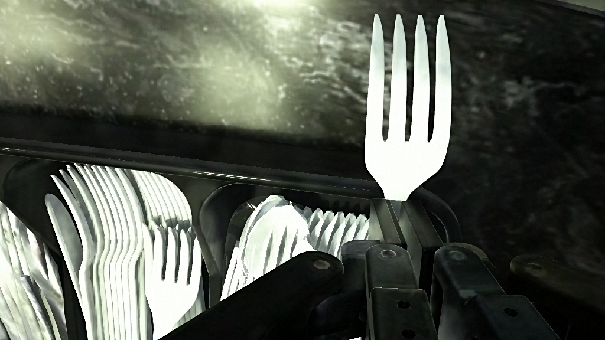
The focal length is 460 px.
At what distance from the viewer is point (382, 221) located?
5.70 inches

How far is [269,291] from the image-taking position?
0.346 ft

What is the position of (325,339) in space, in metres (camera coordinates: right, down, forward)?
(0.006, 0.043, 0.117)

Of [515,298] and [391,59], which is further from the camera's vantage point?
[391,59]

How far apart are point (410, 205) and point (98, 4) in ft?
0.638

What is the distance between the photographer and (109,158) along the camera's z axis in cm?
18.9

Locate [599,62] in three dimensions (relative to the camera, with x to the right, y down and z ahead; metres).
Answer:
(0.145, -0.052, 0.224)

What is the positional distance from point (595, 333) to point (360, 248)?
60 mm

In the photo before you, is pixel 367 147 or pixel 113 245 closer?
pixel 367 147

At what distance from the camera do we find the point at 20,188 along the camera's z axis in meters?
0.220

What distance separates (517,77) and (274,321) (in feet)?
0.634

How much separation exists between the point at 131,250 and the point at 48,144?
0.258 feet

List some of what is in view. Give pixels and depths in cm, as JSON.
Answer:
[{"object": "white fork", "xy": [404, 173], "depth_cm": 15.1}]

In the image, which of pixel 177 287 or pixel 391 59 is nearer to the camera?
pixel 391 59

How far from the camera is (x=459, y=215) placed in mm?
263

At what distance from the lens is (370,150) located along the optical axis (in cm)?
14.7

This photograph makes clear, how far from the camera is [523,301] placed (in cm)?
9.6

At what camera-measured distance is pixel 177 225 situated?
0.795 ft
